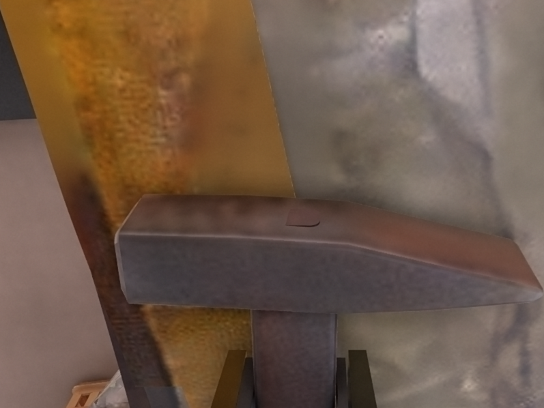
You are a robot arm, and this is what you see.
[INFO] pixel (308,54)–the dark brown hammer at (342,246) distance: 3.8 centimeters.
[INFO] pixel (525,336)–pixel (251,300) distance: 7.7 centimeters.
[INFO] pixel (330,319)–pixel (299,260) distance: 1.7 centimeters.
